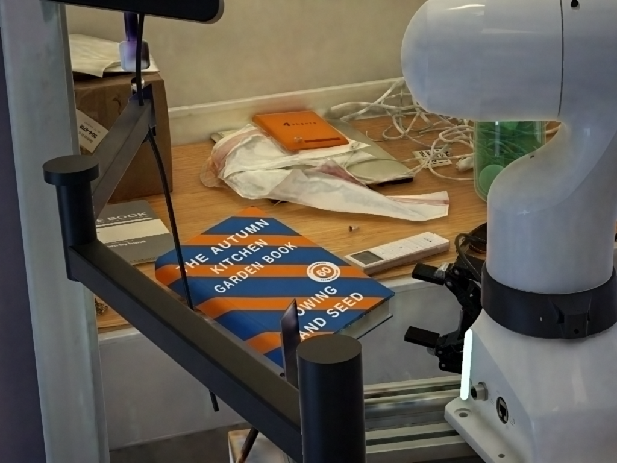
How far into the scene is the orange box at 298,131, counting from the camera, in m? Answer: 2.1
Determine the distance from the white remote control at 381,258 to the orange box at 298,131. (in m) Answer: 0.5
In this image, is the white cloth at 328,192 over 0.9 m away from the camera? Answer: yes
How much farther away does the white remote control at 381,258 sit than the surface at 288,459, in m? Answer: 0.4
